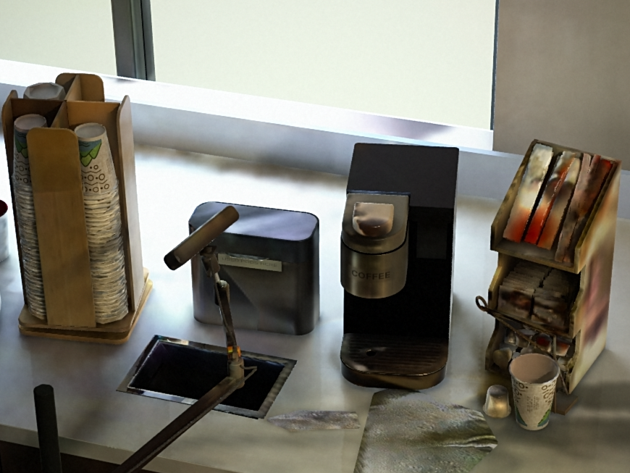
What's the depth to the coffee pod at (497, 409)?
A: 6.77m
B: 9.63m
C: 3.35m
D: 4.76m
C
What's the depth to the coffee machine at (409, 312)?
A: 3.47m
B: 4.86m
A
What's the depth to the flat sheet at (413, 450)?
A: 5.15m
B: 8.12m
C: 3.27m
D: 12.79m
C
